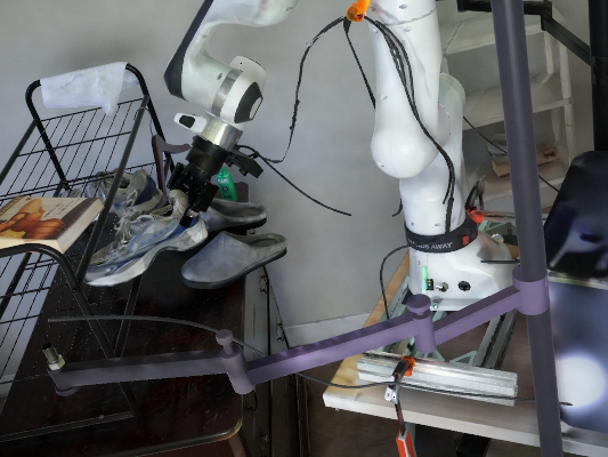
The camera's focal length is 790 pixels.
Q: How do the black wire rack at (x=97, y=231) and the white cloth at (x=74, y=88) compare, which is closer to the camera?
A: The black wire rack
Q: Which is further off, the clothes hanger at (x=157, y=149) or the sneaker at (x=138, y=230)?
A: The clothes hanger
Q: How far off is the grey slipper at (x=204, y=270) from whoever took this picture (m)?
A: 1.72 m
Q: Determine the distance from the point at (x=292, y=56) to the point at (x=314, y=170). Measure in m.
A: 0.37 m
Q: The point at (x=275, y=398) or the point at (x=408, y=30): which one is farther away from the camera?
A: The point at (x=275, y=398)
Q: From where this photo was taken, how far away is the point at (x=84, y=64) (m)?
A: 2.22 m
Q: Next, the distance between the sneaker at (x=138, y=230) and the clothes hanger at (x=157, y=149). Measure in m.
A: 0.40 m
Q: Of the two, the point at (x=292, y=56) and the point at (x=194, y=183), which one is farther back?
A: The point at (x=292, y=56)
